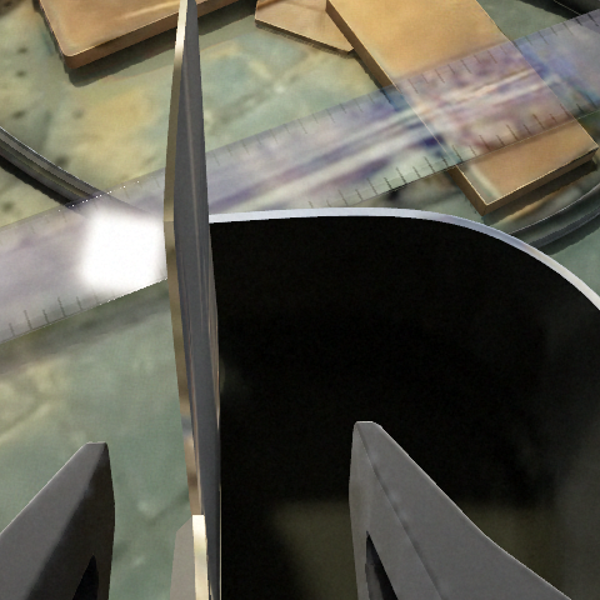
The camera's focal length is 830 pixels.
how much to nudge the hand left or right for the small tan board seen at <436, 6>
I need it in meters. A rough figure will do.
Roughly 0.07 meters to the right for the small tan board seen at <436, 6>.
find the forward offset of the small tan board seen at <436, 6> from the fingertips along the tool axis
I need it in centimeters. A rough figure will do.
21 centimeters or so.
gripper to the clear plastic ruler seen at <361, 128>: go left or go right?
I'm going with right.
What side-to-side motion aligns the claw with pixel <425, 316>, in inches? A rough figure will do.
I'd say 2 inches to the right.
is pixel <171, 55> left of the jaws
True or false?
true
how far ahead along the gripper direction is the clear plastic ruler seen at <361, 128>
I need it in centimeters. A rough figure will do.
16 centimeters from the fingertips.
